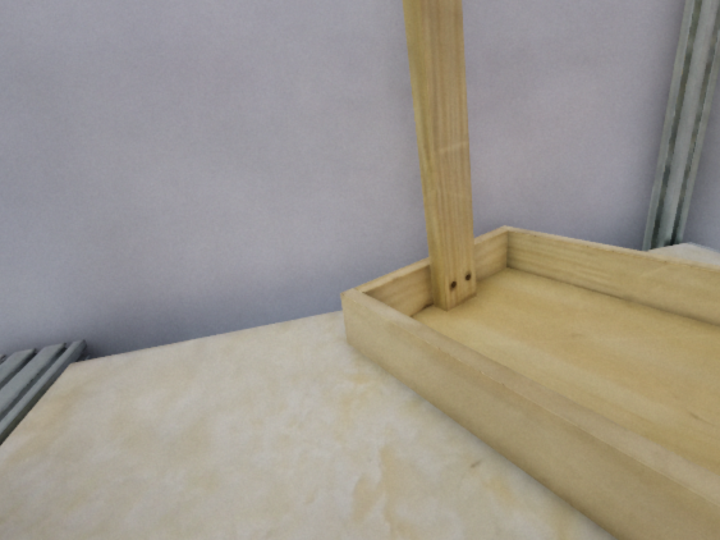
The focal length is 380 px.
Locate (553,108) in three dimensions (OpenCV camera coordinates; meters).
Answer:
(0.224, -0.188, 0.435)

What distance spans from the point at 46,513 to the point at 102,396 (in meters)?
0.11

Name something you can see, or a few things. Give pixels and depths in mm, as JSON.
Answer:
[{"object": "wooden hanger rack", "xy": [636, 376], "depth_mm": 263}]

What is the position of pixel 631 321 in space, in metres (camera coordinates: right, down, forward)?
(0.230, 0.044, 0.323)

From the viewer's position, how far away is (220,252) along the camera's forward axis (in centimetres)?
41.7

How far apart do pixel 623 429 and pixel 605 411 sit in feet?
0.26

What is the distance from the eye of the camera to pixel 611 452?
0.17 metres

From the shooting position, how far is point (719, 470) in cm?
19.7

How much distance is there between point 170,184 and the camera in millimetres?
382

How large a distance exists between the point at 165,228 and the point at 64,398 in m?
0.18

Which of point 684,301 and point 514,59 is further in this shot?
point 514,59

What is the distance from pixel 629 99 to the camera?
45.1 cm

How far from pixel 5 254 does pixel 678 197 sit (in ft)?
2.51

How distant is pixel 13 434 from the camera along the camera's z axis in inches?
11.35

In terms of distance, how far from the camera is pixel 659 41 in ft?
1.42

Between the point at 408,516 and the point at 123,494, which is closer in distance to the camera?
the point at 408,516

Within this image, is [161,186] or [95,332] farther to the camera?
[95,332]

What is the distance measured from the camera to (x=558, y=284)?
39.6 cm
